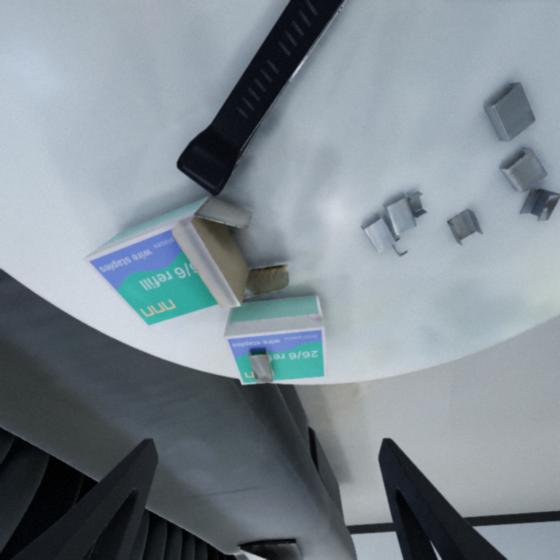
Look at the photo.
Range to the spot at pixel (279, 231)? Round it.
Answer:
15 cm
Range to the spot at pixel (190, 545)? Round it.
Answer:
83 cm
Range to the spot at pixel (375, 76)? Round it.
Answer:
11 cm
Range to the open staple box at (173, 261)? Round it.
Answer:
13 cm
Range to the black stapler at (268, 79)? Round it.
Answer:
9 cm
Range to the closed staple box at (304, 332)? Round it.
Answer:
16 cm
